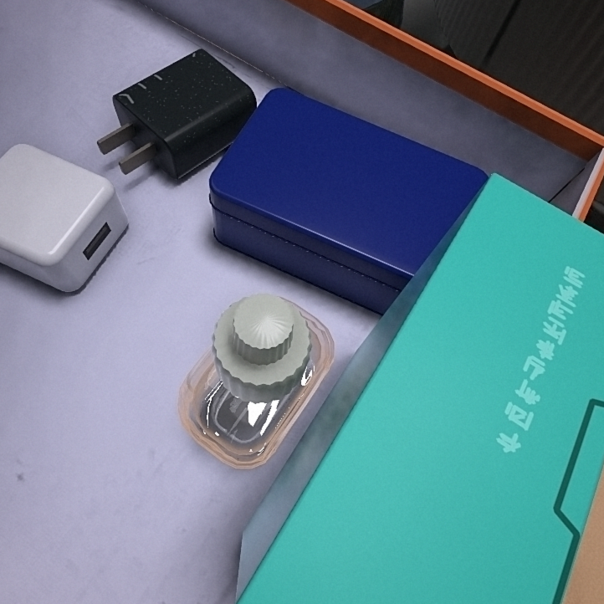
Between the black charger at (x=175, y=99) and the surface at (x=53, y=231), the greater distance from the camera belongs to the black charger at (x=175, y=99).
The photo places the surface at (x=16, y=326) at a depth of 141 millimeters.
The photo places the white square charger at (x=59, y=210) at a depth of 133 millimeters.
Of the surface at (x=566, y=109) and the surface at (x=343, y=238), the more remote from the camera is the surface at (x=566, y=109).
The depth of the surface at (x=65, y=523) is 122 millimeters.
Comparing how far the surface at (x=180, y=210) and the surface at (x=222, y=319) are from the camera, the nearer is the surface at (x=222, y=319).
